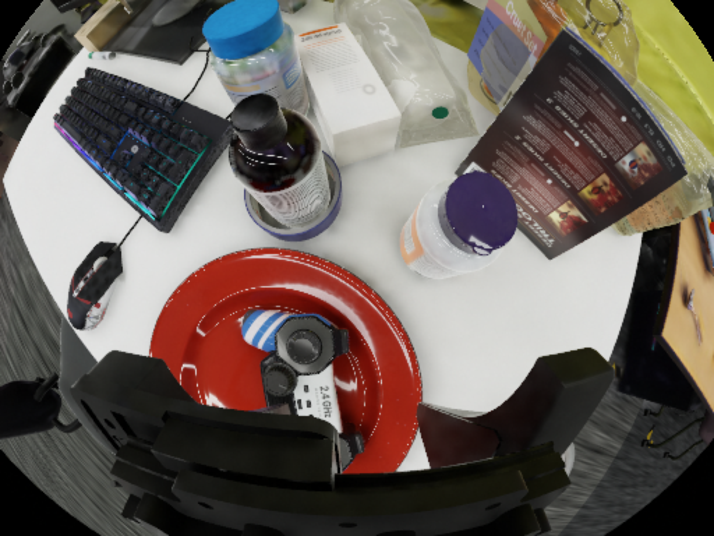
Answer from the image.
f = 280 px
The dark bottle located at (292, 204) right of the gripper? No.
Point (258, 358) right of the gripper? No.
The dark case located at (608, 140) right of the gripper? Yes.
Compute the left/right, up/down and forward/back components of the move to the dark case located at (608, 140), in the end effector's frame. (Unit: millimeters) 186 mm right, 167 mm up and 48 mm forward.
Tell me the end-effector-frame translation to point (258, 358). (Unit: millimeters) 85 mm left, 32 mm down and 83 mm forward.
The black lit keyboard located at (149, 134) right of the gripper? No.
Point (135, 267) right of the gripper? No.
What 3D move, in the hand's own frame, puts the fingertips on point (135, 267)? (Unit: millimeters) 240 mm left, 40 mm up and 125 mm forward.
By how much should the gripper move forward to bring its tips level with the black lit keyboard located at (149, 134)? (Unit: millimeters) 167 mm.
